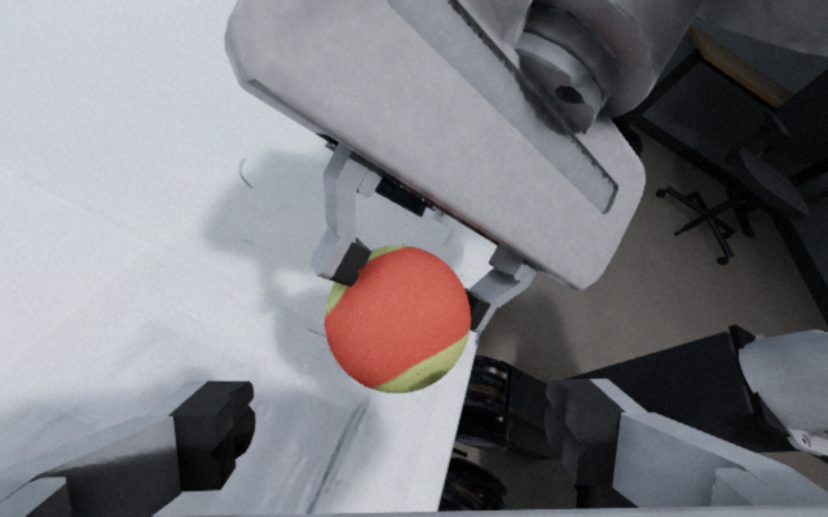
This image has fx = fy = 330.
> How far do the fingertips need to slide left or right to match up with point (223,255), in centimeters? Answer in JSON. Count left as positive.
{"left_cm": 13.8}
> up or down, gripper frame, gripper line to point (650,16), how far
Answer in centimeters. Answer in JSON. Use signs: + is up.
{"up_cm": 11.1}
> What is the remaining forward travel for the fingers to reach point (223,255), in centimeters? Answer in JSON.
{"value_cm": 17.3}
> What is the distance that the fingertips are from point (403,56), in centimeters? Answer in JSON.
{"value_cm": 10.0}
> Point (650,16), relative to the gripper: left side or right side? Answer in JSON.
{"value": "right"}
